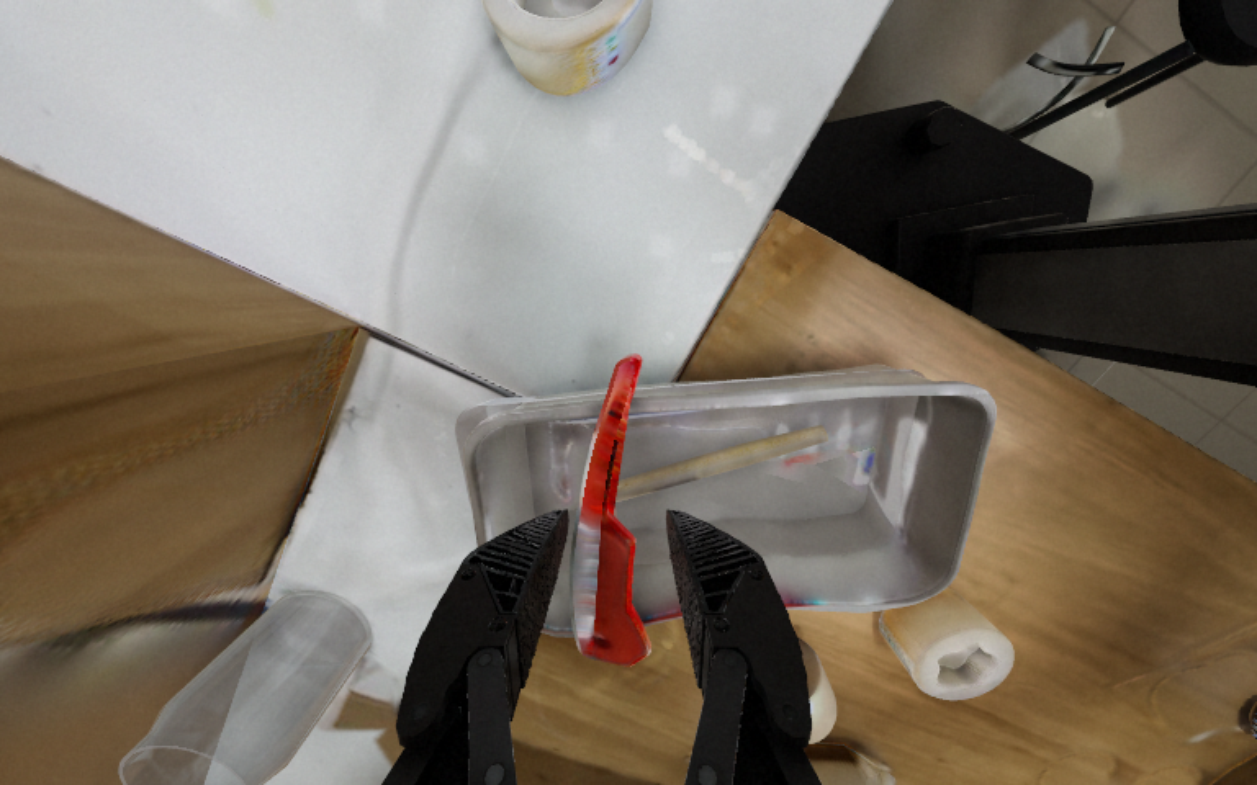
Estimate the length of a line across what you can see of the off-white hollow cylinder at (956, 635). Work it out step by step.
Real size: about 6.6 cm
Opposite edges: (906, 671), (984, 616)
Apparent size = sqrt((984 - 906)^2 + (671 - 616)^2) = 95 px
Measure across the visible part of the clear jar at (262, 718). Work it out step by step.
Real size: about 7.7 cm
Opposite edges: (210, 662), (294, 753)
Apparent size = sqrt((294 - 210)^2 + (753 - 662)^2) = 124 px
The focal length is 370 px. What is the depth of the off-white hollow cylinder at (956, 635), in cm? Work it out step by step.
Depth = focal length * real size / apparent size = 370 * 6.6 / 95 = 25.7 cm
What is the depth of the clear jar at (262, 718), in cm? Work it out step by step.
Depth = focal length * real size / apparent size = 370 * 7.7 / 124 = 23.0 cm
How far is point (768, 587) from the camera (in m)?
0.114
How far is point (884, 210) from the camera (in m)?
0.628
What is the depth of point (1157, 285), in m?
0.365
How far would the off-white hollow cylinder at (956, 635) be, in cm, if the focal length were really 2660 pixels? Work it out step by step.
Depth = focal length * real size / apparent size = 2660 * 6.6 / 95 = 184.8 cm
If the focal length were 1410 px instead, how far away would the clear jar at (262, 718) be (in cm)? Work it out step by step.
Depth = focal length * real size / apparent size = 1410 * 7.7 / 124 = 87.6 cm
